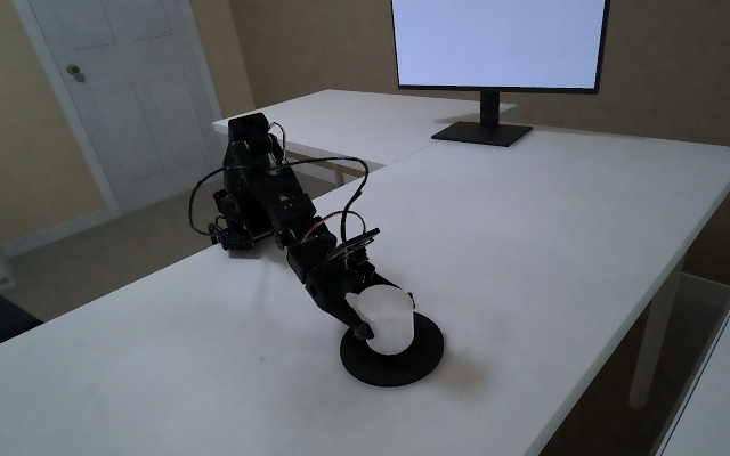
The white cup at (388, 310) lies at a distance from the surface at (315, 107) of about 135.7 centimetres.
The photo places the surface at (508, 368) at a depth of 44.6 centimetres.
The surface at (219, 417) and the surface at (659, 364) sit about 138.7 centimetres from each other.
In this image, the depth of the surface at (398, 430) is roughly 39.9 centimetres.
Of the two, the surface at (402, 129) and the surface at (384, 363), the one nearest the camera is the surface at (384, 363).
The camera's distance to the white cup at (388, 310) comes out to 50.7 centimetres.
